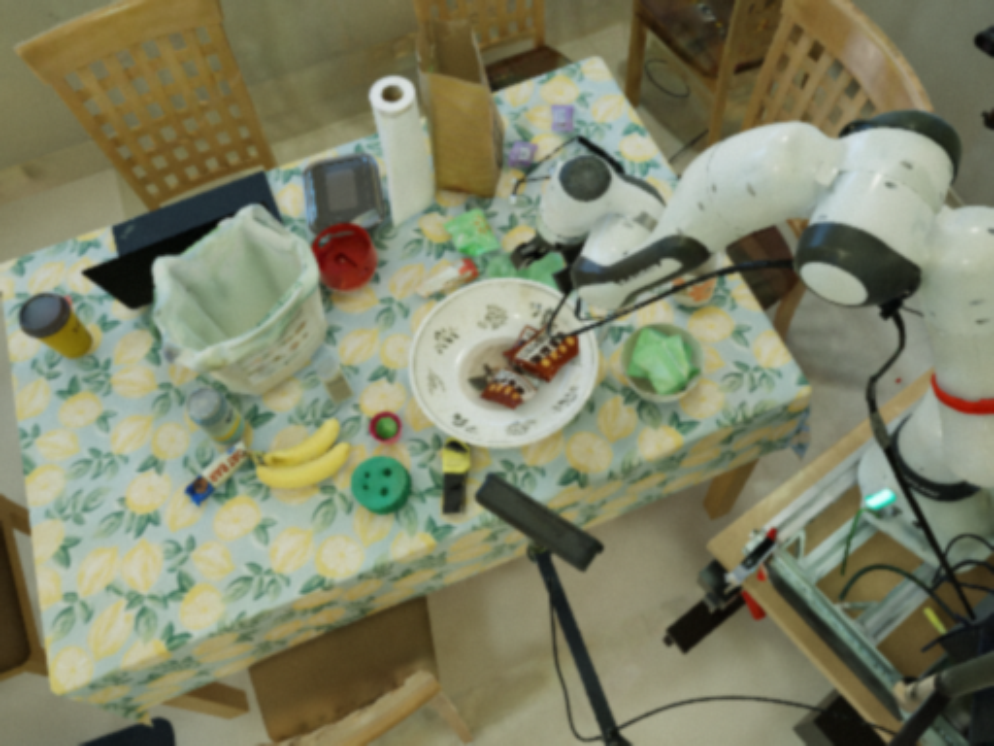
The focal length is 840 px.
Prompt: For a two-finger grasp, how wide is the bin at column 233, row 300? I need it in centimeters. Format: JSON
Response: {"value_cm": 28}

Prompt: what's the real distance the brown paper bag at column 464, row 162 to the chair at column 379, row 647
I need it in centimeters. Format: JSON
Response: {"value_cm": 94}

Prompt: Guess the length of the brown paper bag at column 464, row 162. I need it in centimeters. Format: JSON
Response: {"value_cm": 33}

